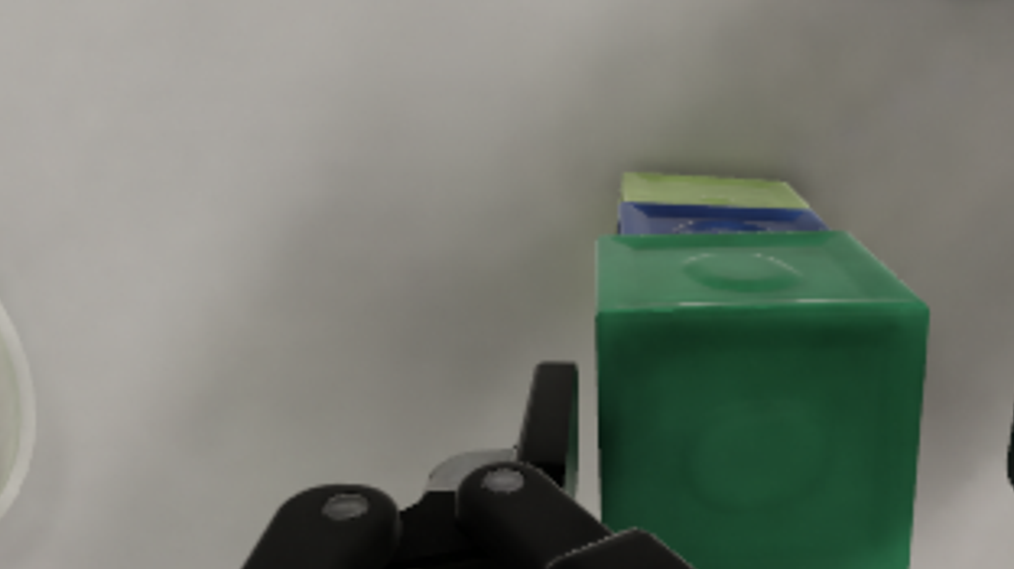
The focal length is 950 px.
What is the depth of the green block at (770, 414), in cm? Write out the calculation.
Physical size ≈ 5.3 cm
Opposite edges: (598, 414), (923, 414)
Size in the image = 923 - 598 = 325 px
Depth = focal length · physical size / size in the image = 950 · 5.3 / 325 = 15.5 cm
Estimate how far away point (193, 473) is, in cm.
33.7
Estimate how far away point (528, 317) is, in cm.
32.1
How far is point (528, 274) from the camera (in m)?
0.317
